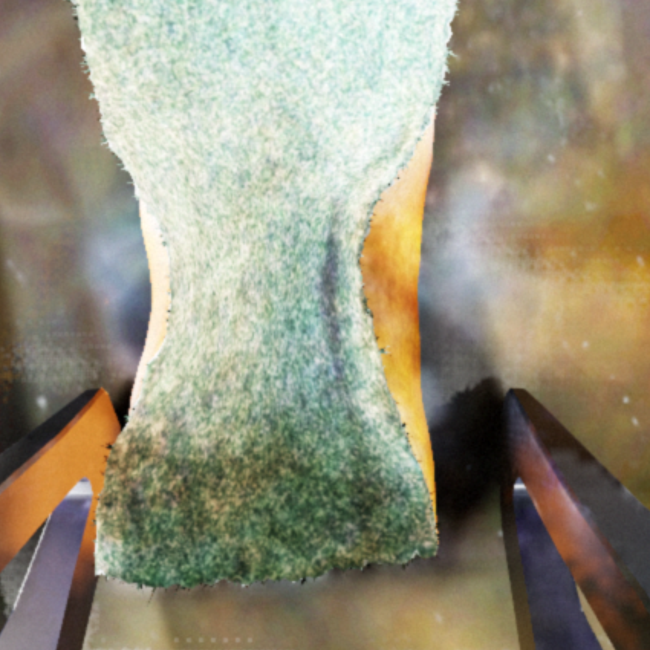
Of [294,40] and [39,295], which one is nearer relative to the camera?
[294,40]

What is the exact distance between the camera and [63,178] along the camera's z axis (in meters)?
0.112

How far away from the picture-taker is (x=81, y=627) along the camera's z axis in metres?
0.098

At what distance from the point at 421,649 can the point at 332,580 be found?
2.2 centimetres

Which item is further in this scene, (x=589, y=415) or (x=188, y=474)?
(x=589, y=415)

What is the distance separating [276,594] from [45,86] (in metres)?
0.103

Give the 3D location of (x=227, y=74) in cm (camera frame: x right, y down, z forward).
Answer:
(-1.3, -3.4, 8.5)

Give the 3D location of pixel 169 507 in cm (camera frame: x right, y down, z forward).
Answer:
(-2.2, 2.6, 8.7)

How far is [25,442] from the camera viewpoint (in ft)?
0.293

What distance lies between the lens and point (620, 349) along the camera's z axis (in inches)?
4.40

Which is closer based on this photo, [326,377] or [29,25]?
[326,377]

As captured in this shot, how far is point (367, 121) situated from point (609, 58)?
0.179 ft

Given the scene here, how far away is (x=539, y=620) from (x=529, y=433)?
28mm

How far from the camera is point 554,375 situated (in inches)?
4.41

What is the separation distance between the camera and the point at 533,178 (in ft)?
0.364

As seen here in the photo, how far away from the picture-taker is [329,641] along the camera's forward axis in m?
0.115

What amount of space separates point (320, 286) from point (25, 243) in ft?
0.194

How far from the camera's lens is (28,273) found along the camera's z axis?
11.3 centimetres

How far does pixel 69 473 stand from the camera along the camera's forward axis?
0.094 m

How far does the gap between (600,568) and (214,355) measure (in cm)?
5.9

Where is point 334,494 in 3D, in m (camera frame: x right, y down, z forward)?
(0.001, 0.025, 0.087)
